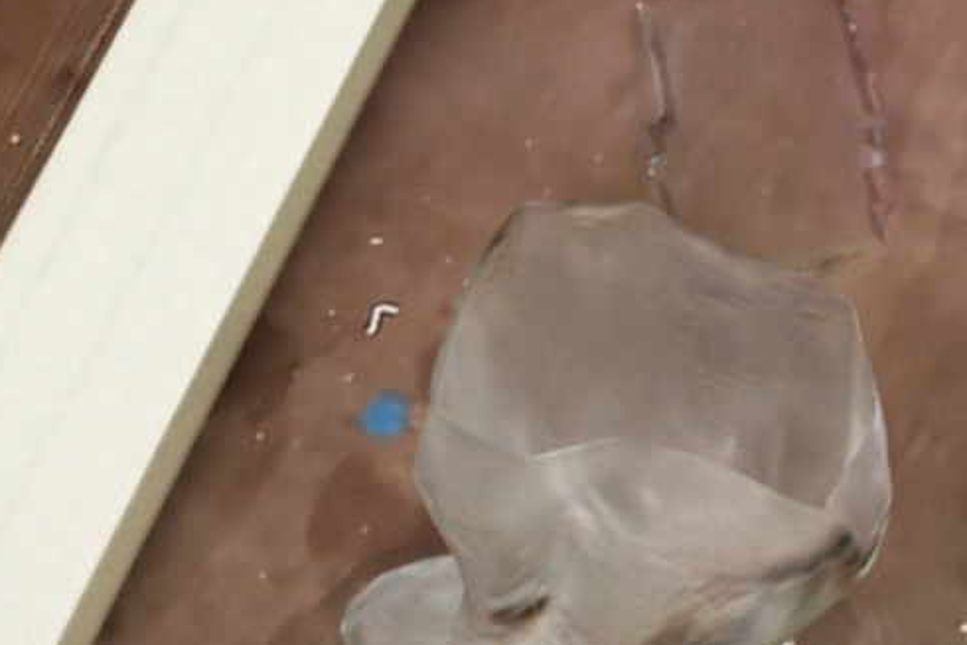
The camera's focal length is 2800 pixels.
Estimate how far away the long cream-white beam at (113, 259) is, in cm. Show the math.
Physical span ≈ 7.1 cm
Endpoints: (19, 211), (250, 330)
Apparent span = √((250 - 19)² + (330 - 211)²) = 260 px
Depth = focal length · physical span / apparent span = 2800 · 7.1 / 260 = 76.5 cm
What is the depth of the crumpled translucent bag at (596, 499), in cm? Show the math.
Physical span ≈ 11.2 cm
Endpoints: (414, 456), (872, 566)
Apparent span = √((872 - 414)² + (566 - 456)²) = 471 px
Depth = focal length · physical span / apparent span = 2800 · 11.2 / 471 = 66.6 cm
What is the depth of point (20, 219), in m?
0.759
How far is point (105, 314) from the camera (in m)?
0.748
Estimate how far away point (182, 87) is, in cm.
77.3
